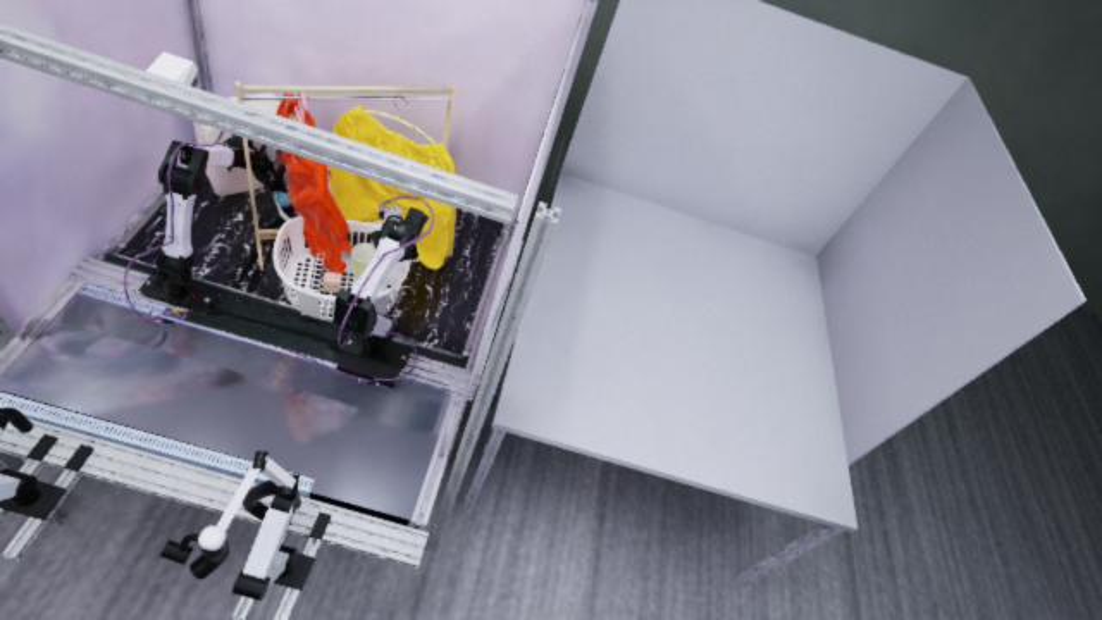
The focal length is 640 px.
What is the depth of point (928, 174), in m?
2.278
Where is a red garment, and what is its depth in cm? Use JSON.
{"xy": [312, 176], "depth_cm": 183.8}
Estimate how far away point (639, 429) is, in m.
2.090
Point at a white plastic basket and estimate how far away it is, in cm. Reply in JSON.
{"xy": [288, 228], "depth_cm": 202.3}
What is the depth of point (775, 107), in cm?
243.3
